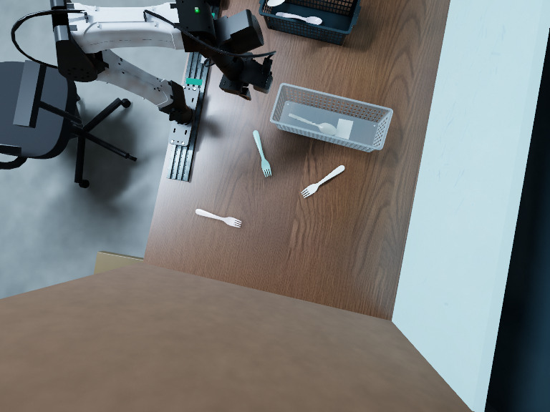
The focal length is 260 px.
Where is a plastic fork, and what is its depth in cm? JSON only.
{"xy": [341, 169], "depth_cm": 84.7}
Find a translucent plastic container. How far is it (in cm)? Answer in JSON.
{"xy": [352, 125], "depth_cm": 85.4}
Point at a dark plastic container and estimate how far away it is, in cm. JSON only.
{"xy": [331, 29], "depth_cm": 79.9}
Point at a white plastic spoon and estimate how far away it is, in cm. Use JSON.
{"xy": [330, 130], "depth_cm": 84.8}
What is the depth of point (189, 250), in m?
0.89
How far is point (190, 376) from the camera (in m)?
0.38
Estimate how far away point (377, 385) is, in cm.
45.0
